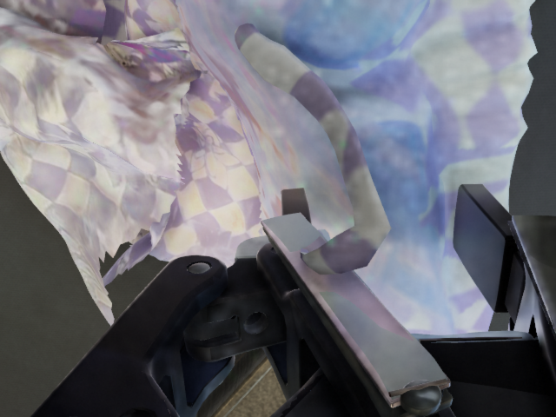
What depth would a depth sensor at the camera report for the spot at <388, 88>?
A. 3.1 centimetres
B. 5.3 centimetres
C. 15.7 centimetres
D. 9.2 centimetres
C
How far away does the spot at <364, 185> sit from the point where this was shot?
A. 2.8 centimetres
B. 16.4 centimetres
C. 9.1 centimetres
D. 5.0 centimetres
C
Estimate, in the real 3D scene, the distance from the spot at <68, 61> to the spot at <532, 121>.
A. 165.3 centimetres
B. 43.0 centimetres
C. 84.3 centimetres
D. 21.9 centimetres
D
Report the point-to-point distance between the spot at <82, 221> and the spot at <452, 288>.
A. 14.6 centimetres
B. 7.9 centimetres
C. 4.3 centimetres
A
